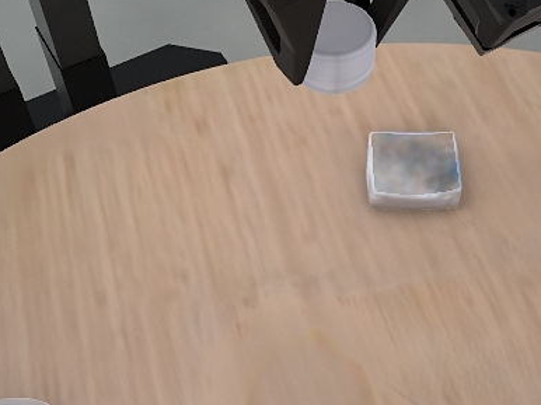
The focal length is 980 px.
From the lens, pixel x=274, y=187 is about 69.8 cm away.
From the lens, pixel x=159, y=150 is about 72.7 cm away.
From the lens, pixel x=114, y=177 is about 71.5 cm away.
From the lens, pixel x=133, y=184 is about 70.9 cm away.
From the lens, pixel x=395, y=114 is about 73.2 cm away.
